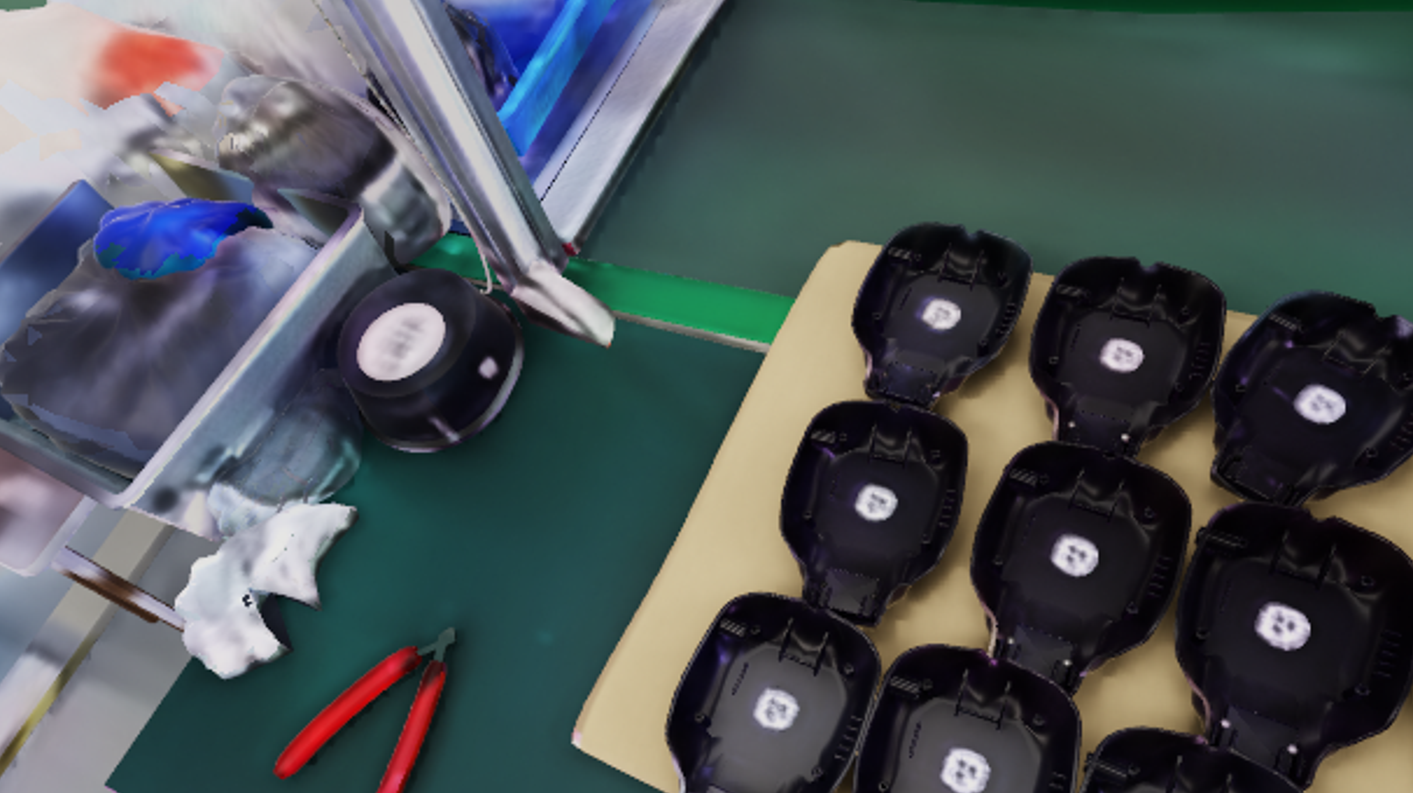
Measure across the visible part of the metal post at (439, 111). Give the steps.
Physical size ≈ 5.0 cm
Endpoints: (408, 131), (482, 86)
Size in the image = √((482 − 408)² + (131 − 86)²) = 87 px
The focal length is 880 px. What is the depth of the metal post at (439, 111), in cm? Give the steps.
Distance from the camera = focal length × physical size / size in the image = 880 × 5.0 / 87 = 50.6 cm
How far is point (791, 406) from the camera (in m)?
0.537
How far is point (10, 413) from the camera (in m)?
0.683
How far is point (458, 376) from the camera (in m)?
0.560
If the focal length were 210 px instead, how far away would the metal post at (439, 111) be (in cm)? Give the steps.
Distance from the camera = focal length × physical size / size in the image = 210 × 5.0 / 87 = 12.1 cm
